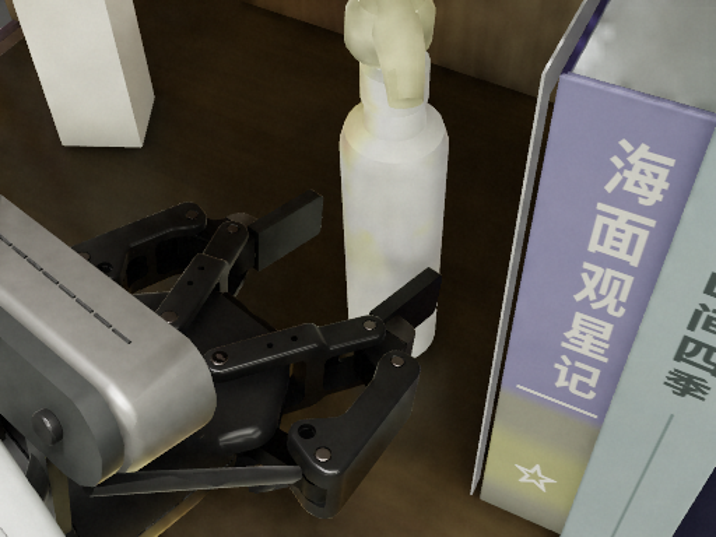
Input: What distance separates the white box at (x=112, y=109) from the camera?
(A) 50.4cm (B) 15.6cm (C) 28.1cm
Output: (A) 50.4cm
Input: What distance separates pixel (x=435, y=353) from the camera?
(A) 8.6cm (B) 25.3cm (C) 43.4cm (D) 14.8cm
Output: (C) 43.4cm
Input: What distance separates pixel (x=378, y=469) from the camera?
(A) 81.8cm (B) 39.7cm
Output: (B) 39.7cm
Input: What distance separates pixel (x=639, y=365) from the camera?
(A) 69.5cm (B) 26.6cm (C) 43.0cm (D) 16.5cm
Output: (B) 26.6cm
